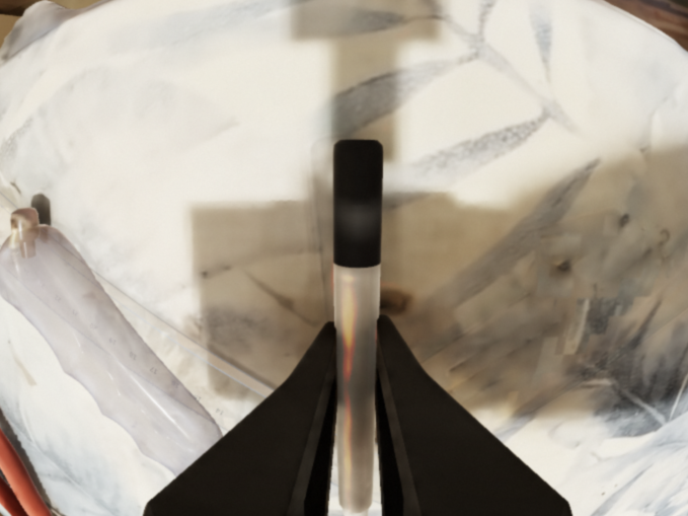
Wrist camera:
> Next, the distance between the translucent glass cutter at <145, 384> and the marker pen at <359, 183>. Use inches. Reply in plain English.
Measured point to point, the translucent glass cutter at <145, 384> and the marker pen at <359, 183> are 3.9 inches apart.
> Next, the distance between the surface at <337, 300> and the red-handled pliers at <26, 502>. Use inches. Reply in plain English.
Measured point to point, the surface at <337, 300> and the red-handled pliers at <26, 502> are 9.4 inches apart.
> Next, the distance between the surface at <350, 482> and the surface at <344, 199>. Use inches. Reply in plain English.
Measured point to point, the surface at <350, 482> and the surface at <344, 199> are 3.5 inches apart.
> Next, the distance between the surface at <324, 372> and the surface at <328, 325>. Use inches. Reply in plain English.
Measured point to point, the surface at <324, 372> and the surface at <328, 325> are 1.0 inches apart.
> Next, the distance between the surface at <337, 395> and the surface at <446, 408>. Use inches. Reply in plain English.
Measured point to point, the surface at <337, 395> and the surface at <446, 408> are 2.1 inches apart.
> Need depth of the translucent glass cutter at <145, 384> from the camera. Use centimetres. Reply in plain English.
Relative to the camera, the translucent glass cutter at <145, 384> sits at a depth of 12.3 centimetres.
